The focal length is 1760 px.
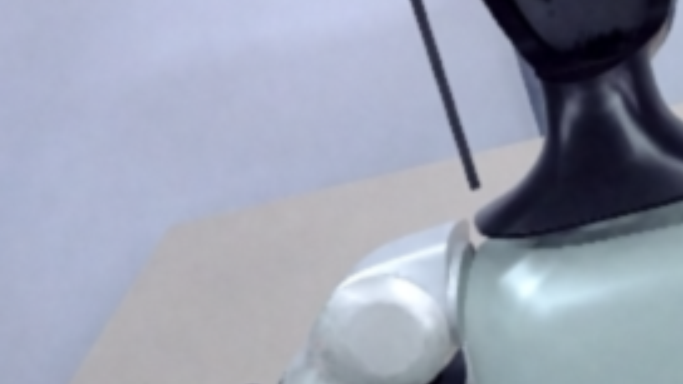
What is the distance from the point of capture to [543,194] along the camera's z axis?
0.86 metres

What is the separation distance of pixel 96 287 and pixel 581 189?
138.9 cm

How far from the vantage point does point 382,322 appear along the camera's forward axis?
92.4cm

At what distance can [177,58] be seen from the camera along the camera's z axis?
2.06 metres

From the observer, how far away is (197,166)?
211.0cm

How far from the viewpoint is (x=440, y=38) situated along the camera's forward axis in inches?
80.23

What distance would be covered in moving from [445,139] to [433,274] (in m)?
1.17

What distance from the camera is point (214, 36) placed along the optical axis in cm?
204.9

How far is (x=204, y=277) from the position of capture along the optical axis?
1.85m

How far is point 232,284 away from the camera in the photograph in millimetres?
1809

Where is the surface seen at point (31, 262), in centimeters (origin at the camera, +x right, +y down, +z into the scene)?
(-37.1, 8.5, 216.6)

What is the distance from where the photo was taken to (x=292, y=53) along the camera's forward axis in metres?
2.05

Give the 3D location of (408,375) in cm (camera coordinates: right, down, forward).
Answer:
(3.5, 9.6, 92.7)

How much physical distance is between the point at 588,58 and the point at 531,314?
0.510 ft

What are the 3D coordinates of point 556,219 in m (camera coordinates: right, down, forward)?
(0.105, 0.013, 0.856)
